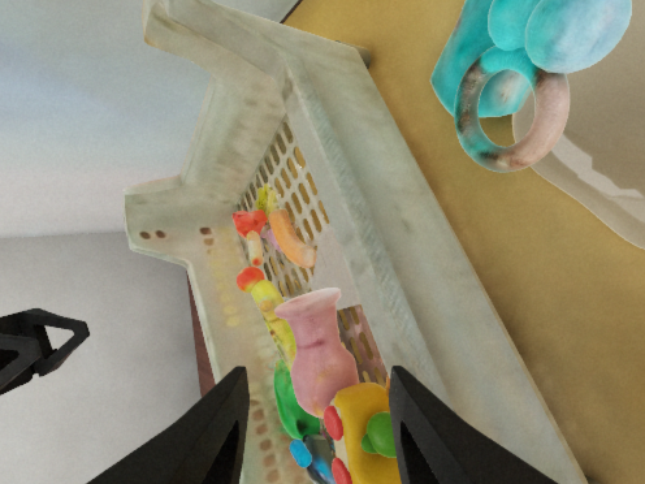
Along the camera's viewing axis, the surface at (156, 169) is 935 millimetres out.
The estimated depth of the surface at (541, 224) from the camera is 205 millimetres.
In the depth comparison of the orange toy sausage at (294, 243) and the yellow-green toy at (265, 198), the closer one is the orange toy sausage.
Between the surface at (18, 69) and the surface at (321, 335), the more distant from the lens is the surface at (18, 69).
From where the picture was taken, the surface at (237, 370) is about 98 millimetres away.
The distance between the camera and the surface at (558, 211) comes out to 198 millimetres.
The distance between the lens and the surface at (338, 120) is 226 millimetres.
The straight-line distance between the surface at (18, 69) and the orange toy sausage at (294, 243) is 402 millimetres.
